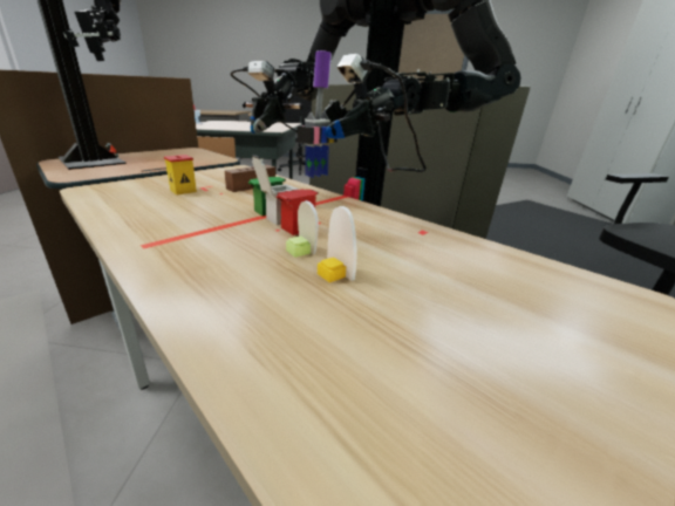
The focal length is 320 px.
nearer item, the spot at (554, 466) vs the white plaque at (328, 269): spot at (554, 466)
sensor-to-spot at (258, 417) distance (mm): 274
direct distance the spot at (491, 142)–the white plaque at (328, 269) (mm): 1163
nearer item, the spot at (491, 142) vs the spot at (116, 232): spot at (116, 232)
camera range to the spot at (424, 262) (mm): 565
